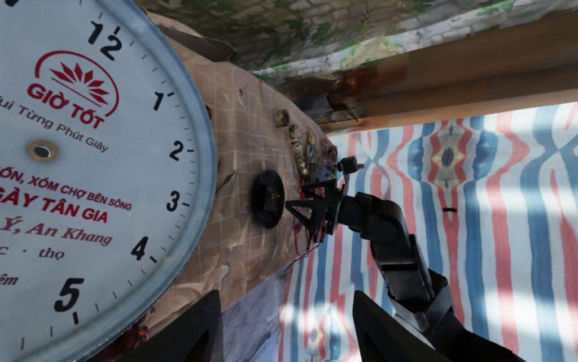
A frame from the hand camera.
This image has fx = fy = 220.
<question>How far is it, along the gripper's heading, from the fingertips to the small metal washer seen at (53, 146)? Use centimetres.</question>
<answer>Still 6.7 cm.</answer>
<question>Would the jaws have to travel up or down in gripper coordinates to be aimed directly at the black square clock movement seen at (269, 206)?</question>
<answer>In the end effector's frame, pointing straight at the black square clock movement seen at (269, 206) requires the gripper to move down.</answer>
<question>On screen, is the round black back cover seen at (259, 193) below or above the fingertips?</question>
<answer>In the 2D image, the round black back cover seen at (259, 193) is above the fingertips.</answer>
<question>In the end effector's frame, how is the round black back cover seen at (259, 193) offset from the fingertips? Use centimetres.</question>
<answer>Move 6.1 cm to the left, 7.5 cm down and 34.7 cm forward.</answer>
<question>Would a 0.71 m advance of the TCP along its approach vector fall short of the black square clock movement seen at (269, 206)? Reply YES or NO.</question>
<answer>NO</answer>
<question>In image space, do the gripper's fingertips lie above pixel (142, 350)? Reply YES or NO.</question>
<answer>YES.</answer>
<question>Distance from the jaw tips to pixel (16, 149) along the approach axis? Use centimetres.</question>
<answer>Roughly 5.3 cm.</answer>
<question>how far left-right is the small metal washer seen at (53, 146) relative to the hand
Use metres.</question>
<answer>It's 0.159 m to the left.</answer>
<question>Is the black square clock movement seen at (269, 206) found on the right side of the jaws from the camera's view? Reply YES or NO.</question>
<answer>NO</answer>
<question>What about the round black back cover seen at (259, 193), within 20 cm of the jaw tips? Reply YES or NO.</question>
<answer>NO</answer>
